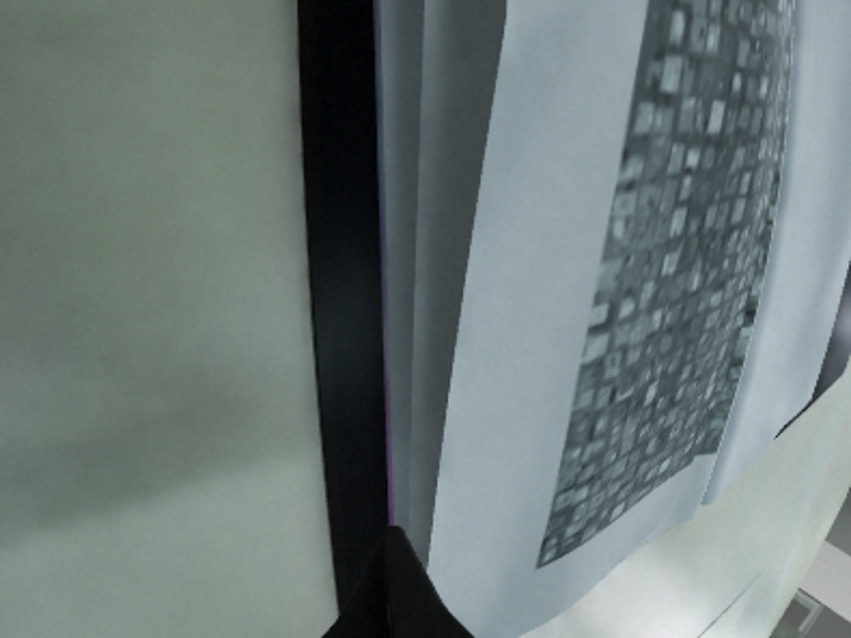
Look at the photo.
shift to point the gripper at the surface at (681, 167)	Right 75 mm / up 68 mm
left/right shift for the surface at (266, 132)	Left 22 mm
wrist cam up-down from the gripper axis to the surface at (266, 132)	Up 75 mm
